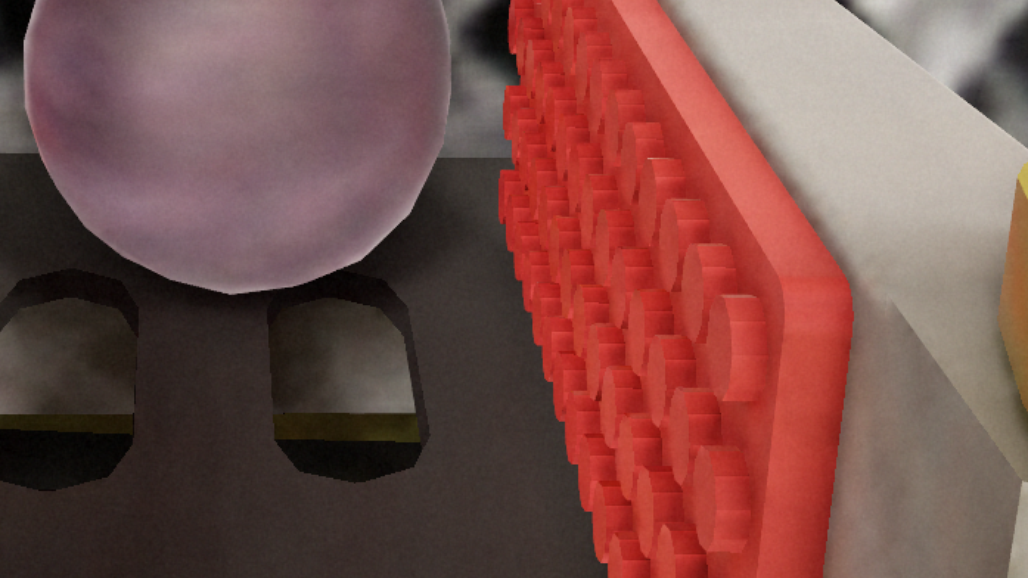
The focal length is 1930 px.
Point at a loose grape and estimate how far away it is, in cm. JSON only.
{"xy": [304, 127], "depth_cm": 10.4}
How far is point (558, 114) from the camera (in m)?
0.091
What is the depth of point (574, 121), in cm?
8.8
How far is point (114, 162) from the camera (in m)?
0.105
